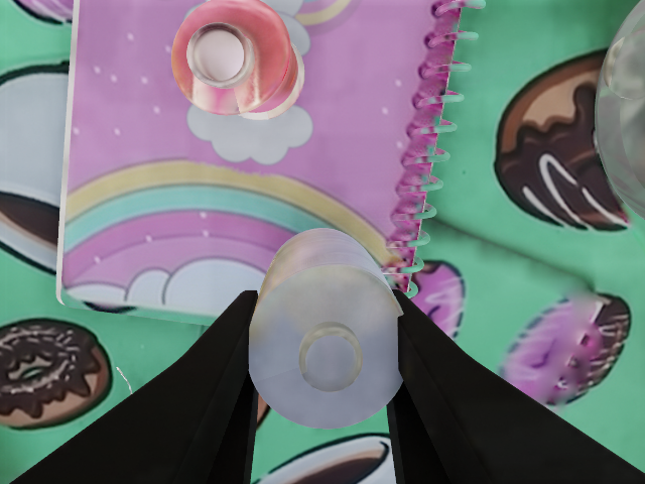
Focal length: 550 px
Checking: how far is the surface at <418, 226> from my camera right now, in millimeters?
164 mm

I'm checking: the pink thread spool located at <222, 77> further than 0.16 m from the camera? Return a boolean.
false

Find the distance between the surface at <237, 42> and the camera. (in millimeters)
112 mm

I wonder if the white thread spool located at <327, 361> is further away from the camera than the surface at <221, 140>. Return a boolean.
false

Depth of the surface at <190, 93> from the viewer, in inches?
3.9 in

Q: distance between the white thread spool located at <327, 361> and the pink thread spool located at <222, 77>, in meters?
0.060 m

